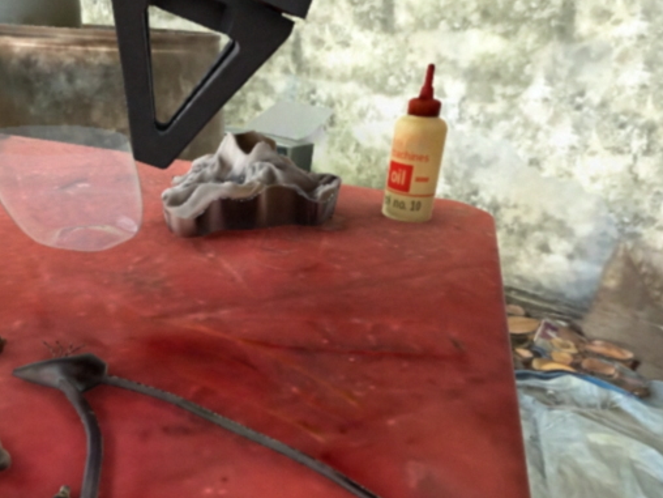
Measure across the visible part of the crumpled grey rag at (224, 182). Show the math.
Real size ≈ 12.9 cm
Endpoints: (168, 188), (329, 173)
Size in the image = √((329 − 168)² + (188 − 173)²) = 162 px
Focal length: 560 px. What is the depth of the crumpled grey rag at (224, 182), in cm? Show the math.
Depth = focal length × real size / size in the image = 560 × 12.9 / 162 = 44.6 cm
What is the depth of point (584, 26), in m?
1.544
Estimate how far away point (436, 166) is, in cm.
42.3
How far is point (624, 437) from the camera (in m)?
1.080
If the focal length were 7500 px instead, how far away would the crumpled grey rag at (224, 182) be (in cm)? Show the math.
Depth = focal length × real size / size in the image = 7500 × 12.9 / 162 = 597.2 cm
